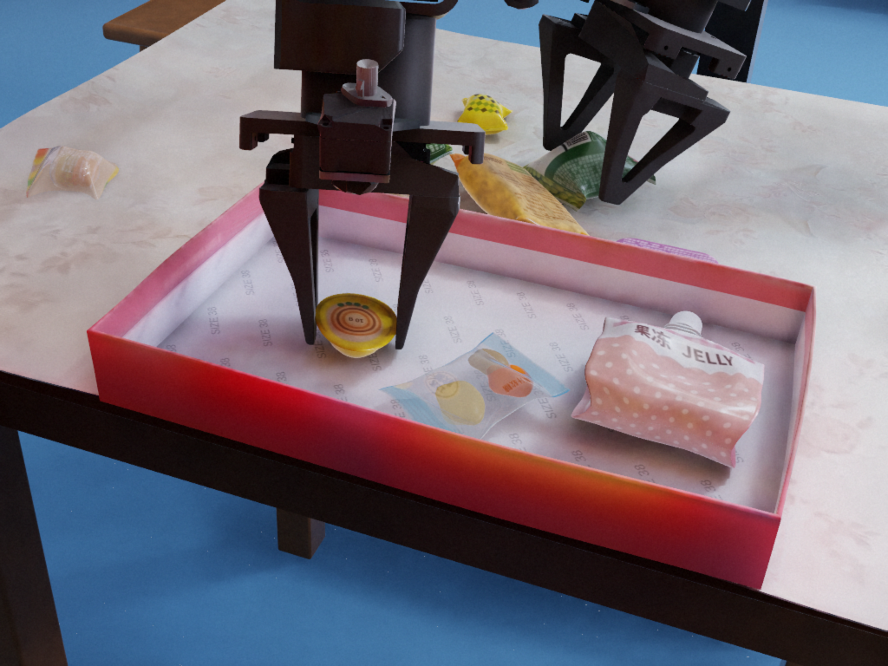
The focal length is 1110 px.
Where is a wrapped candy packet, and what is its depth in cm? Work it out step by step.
Pixel: (62, 160)
Edge pixels: (31, 171), (116, 173)
Size in the image = sqrt((116 - 31)^2 + (173 - 171)^2) = 85 px
Real size ≈ 4.9 cm
Depth = focal length * real size / size in the image = 1110 * 4.9 / 85 = 64.0 cm
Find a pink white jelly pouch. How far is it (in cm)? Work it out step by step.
Pixel: (688, 368)
Edge pixels: (589, 356), (759, 410)
Size in the image = sqrt((759 - 589)^2 + (410 - 356)^2) = 178 px
Real size ≈ 7.1 cm
Depth = focal length * real size / size in the image = 1110 * 7.1 / 178 = 44.3 cm
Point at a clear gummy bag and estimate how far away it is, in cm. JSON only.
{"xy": [474, 375], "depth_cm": 46.8}
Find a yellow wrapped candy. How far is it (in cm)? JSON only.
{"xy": [493, 111], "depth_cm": 72.4}
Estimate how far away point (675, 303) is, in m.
0.551
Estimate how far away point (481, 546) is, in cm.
52.3
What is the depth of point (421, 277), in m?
0.483
